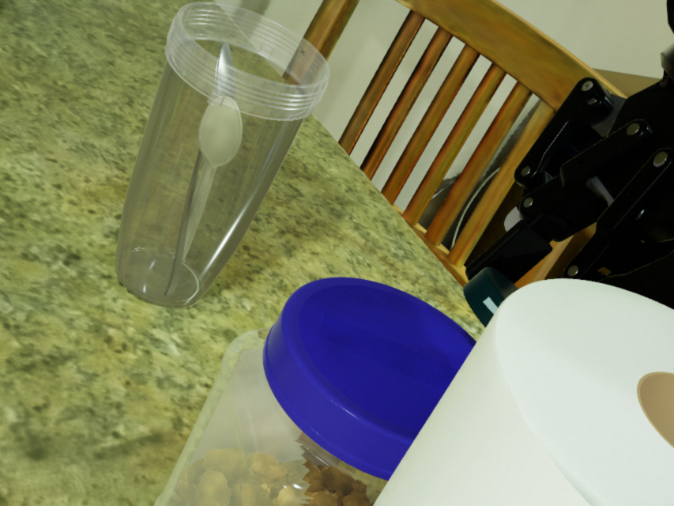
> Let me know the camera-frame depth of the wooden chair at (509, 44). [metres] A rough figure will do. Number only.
1.41
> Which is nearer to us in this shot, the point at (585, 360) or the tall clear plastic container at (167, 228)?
point at (585, 360)
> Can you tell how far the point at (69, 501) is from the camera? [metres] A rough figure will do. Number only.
0.58
